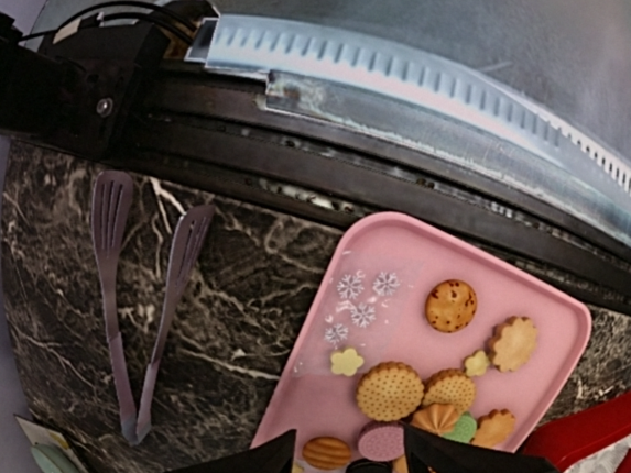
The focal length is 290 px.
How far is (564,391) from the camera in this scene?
0.170m

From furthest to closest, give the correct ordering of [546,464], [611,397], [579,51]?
1. [611,397]
2. [579,51]
3. [546,464]

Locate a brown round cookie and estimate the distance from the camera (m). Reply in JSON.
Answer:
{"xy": [447, 307], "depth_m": 0.162}

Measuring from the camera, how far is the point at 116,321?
0.190m

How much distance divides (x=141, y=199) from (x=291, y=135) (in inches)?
4.66

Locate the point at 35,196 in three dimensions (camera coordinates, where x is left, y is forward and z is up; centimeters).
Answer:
(29.0, 20.4, 4.1)

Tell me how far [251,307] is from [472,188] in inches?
6.42

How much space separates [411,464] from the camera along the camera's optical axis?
0.089 metres

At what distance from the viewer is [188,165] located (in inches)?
7.57

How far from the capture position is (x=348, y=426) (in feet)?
0.614

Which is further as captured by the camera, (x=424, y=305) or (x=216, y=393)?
(x=216, y=393)

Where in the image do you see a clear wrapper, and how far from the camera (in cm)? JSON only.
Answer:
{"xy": [351, 345], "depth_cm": 17.3}

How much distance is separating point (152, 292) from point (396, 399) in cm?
19.0

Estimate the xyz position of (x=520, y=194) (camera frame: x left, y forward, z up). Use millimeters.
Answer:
(-136, 162, 29)

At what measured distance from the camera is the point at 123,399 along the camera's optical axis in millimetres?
196

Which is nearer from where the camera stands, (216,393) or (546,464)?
(546,464)

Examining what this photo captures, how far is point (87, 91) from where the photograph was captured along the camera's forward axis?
0.153 m

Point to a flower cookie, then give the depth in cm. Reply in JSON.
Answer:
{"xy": [506, 342], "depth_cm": 15.8}

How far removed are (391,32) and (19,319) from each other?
497 millimetres

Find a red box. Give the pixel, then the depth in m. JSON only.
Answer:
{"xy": [575, 436], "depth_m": 0.143}

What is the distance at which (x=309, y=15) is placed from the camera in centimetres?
16.1
